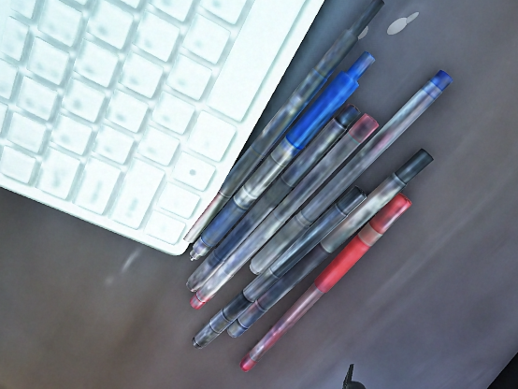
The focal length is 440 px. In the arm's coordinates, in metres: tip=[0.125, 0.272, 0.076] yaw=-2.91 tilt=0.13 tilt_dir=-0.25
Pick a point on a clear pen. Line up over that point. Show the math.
Clear pen: at (303, 225)
Where the gripper would land: (296, 170)
Gap right in the picture ≈ 0.004 m
Gap up in the picture ≈ -0.031 m
Picture right, in the arm's axes = (cos(yaw), sin(yaw)) = (cos(-2.91), sin(-2.91)) = (-0.973, -0.230)
Picture up, in the arm's axes = (-sin(yaw), cos(yaw)) = (0.230, -0.973)
Move = gap right × picture right + gap up × picture up = 0.004 × (-0.973, -0.230) + (-0.031) × (0.230, -0.973) = (-0.011, 0.029) m
Target = tip + move = (0.125, 0.272) + (-0.011, 0.029) = (0.114, 0.301) m
Length of the move = √((-0.011)² + 0.029²) = 0.031 m
Lined up before the move (within 0.02 m)? 0.031 ≥ 0.02, so no
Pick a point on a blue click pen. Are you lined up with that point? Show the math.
Blue click pen: at (339, 94)
Where the gripper would land: (296, 170)
Gap right in the picture ≈ 0.019 m
Gap up in the picture ≈ 0.039 m
Picture right, in the arm's axes = (cos(yaw), sin(yaw)) = (cos(-2.91), sin(-2.91)) = (-0.973, -0.230)
Picture up, in the arm's axes = (-sin(yaw), cos(yaw)) = (0.230, -0.973)
Move = gap right × picture right + gap up × picture up = 0.019 × (-0.973, -0.230) + 0.039 × (0.230, -0.973) = (-0.010, -0.042) m
Target = tip + move = (0.125, 0.272) + (-0.010, -0.042) = (0.115, 0.230) m
Length of the move = √((-0.010)² + (-0.042)²) = 0.043 m
Lined up (within 0.02 m)? 0.043 ≥ 0.02, so no
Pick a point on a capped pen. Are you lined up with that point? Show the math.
Capped pen: at (359, 195)
Where the gripper would land: (296, 170)
Gap right in the picture ≈ 0.031 m
Gap up in the picture ≈ -0.013 m
Picture right, in the arm's axes = (cos(yaw), sin(yaw)) = (cos(-2.91), sin(-2.91)) = (-0.973, -0.230)
Picture up, in the arm's axes = (-sin(yaw), cos(yaw)) = (0.230, -0.973)
Move = gap right × picture right + gap up × picture up = 0.031 × (-0.973, -0.230) + (-0.013) × (0.230, -0.973) = (-0.033, 0.006) m
Target = tip + move = (0.125, 0.272) + (-0.033, 0.006) = (0.092, 0.278) m
Length of the move = √((-0.033)² + 0.006²) = 0.034 m
Lined up (within 0.02 m)? 0.034 ≥ 0.02, so no
